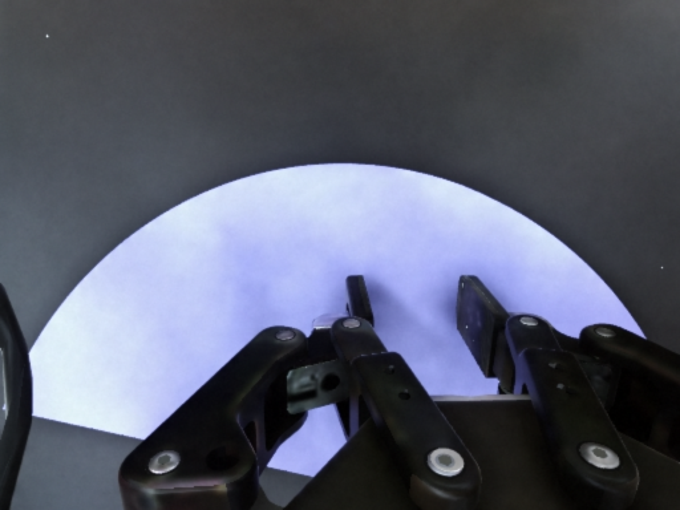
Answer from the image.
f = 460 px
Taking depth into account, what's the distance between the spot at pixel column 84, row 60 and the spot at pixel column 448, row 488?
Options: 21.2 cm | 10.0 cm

21.2 cm

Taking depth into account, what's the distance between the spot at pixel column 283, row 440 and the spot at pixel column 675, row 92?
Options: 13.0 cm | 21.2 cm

21.2 cm

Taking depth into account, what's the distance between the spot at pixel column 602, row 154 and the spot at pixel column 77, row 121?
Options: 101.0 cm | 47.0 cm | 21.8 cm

21.8 cm

